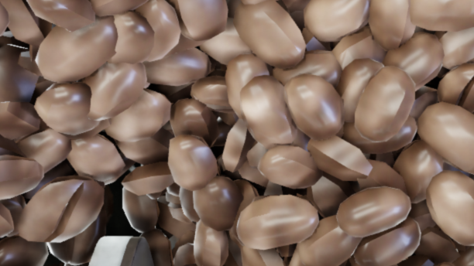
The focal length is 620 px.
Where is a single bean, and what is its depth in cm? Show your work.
Position in the image: (392, 205)
Opposite edges: (337, 222), (409, 198)
Span in pixels = sqrt((409 - 337)**2 + (222 - 198)**2) = 76 px
Real span ~ 1.0 cm
Distance from the camera = focal length * real span / span in pixels = 620 * 1.0 / 76 = 8.2 cm
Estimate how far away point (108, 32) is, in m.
0.07
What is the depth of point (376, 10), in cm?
8.4
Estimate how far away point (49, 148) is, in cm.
8.4
